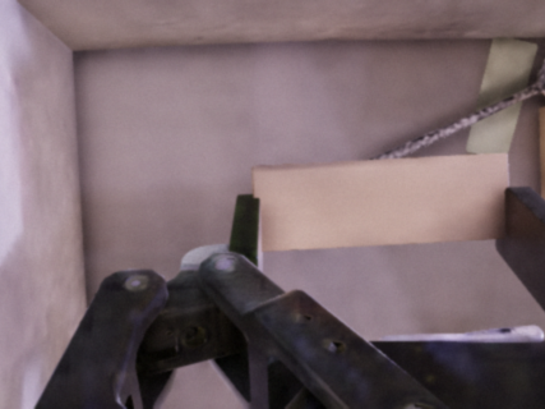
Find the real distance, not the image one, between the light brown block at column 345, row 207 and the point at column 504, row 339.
6.7 cm.
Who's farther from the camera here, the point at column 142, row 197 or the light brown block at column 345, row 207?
The point at column 142, row 197.
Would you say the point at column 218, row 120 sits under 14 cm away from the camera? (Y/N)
N.
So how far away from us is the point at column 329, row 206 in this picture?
15.5 cm.
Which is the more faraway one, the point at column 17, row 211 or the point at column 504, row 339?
The point at column 17, row 211.
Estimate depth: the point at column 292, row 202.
15.5 cm.
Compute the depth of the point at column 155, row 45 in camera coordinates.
23.3 cm.
